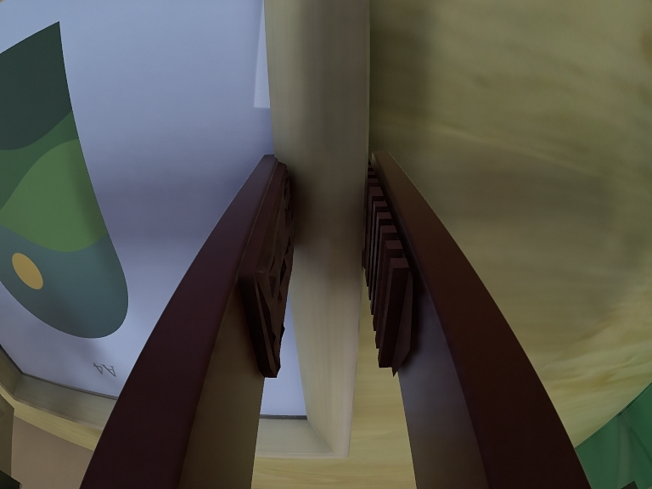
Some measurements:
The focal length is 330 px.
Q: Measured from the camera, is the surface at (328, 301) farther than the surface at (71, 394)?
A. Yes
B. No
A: B. No
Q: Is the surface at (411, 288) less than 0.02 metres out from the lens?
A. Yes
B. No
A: B. No
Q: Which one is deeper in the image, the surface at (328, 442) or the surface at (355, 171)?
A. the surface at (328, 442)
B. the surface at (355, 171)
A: A. the surface at (328, 442)
